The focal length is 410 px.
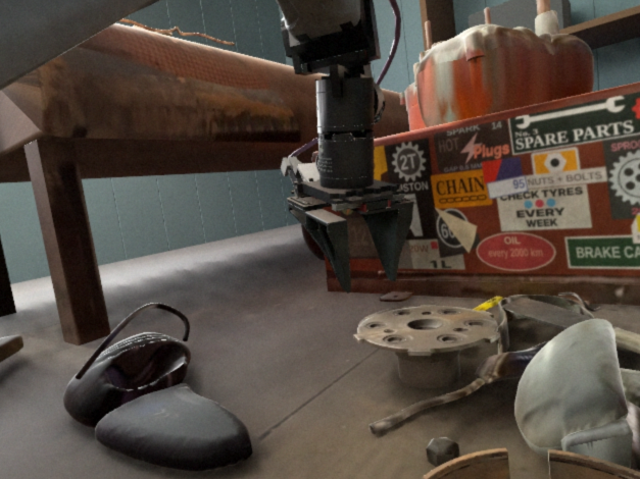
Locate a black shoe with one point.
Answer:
[136, 404]

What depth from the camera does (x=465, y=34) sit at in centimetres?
47.9

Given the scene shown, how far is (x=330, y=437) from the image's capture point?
26.5 centimetres

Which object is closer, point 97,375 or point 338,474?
point 338,474

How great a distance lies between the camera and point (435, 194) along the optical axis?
530mm

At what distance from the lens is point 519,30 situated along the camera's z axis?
477 mm

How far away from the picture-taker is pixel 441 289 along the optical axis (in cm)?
54.5

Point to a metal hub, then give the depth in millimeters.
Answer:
(434, 344), 282 millimeters

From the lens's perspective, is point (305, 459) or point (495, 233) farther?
point (495, 233)

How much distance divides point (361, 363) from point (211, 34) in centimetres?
206.8

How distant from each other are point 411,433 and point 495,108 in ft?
1.30

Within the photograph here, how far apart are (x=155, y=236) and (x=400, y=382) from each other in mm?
1610

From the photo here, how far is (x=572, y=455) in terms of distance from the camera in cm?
17.3

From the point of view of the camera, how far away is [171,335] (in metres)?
0.53

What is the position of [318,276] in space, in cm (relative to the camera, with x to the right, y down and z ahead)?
(-0.2, 7.2, 79.0)

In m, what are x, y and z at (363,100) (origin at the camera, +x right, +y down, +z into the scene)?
(0.041, -0.132, 0.389)

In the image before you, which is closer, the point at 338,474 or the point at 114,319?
the point at 338,474

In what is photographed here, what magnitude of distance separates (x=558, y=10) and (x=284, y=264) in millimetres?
1258

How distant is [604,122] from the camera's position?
0.41 meters
